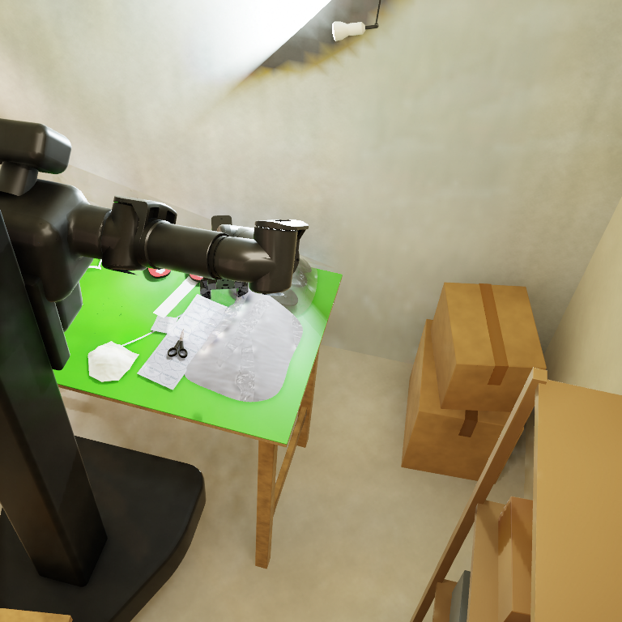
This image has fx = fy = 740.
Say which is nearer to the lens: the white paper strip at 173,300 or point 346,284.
white paper strip at 173,300
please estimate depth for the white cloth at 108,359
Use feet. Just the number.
6.1
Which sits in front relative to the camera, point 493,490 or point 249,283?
point 249,283
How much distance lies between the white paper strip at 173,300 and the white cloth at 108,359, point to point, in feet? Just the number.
0.9
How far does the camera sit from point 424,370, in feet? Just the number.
8.4
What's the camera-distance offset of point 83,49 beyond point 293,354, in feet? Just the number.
1.1
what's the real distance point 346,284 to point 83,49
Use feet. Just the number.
4.0
